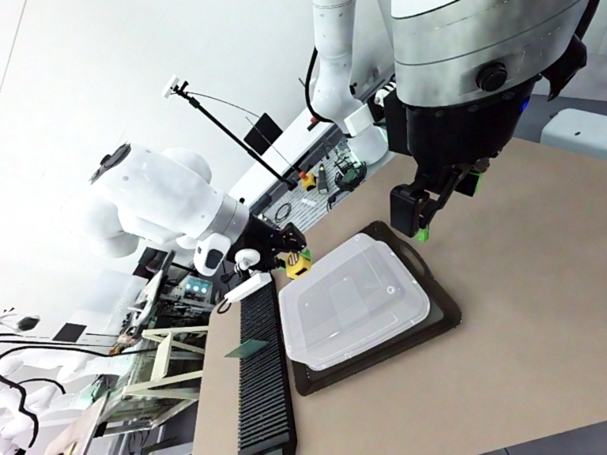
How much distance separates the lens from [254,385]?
517mm

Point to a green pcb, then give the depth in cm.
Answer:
(244,351), 55.8 cm

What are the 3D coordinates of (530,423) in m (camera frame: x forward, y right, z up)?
(0.243, 0.298, -0.257)

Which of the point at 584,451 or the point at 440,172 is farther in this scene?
the point at 584,451

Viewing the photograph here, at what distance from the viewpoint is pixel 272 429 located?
42.9cm

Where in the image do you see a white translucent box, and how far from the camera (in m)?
(318, 313), 0.399 m

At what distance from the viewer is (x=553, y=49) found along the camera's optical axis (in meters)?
0.094

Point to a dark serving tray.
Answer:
(306, 382)

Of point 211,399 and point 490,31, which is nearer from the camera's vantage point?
point 490,31

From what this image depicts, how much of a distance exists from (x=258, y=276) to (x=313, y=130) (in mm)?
1228

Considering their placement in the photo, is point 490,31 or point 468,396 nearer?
point 490,31

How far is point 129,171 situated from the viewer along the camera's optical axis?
0.683 feet

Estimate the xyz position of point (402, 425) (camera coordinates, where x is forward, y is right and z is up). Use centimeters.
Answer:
(31.6, 16.9, -33.8)

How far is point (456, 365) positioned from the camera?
0.309 meters

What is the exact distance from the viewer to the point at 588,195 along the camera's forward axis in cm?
30.3

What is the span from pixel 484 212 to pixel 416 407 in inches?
15.37

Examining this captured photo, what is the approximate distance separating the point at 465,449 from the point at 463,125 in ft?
1.410

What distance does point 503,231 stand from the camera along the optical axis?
0.349 meters

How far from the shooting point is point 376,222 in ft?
1.661

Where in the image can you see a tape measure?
(299, 267)

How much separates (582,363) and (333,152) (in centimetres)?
108.4
